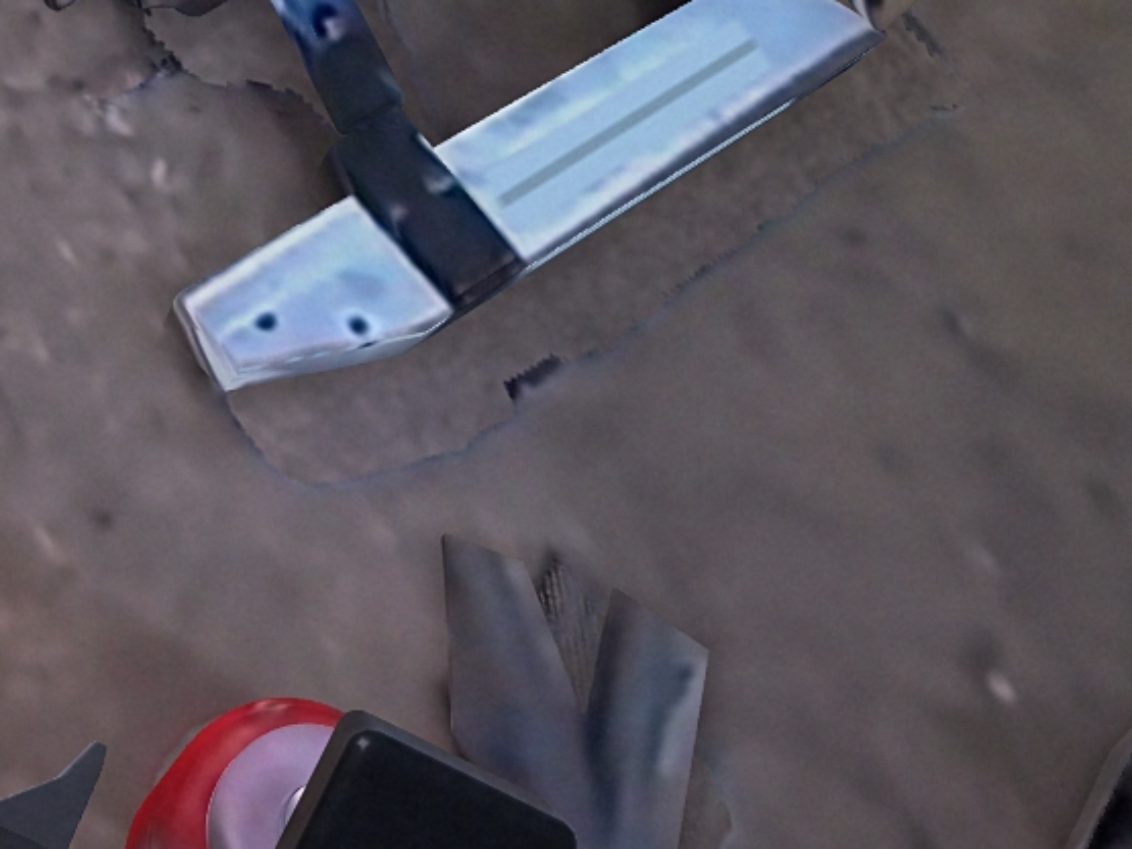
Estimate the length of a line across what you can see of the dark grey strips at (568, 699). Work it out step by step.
Real size: about 8.8 cm
Edges: (449, 680), (697, 720)
Size in pixels = sqrt((697 - 449)^2 + (720 - 680)^2) = 251 px
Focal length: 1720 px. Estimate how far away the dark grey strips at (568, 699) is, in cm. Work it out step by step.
Depth = focal length * real size / size in pixels = 1720 * 8.8 / 251 = 60.3 cm
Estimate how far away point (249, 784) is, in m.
0.369
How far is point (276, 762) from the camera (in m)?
0.372
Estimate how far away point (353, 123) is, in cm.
57.7
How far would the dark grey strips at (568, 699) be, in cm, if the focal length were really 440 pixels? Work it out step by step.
Depth = focal length * real size / size in pixels = 440 * 8.8 / 251 = 15.4 cm
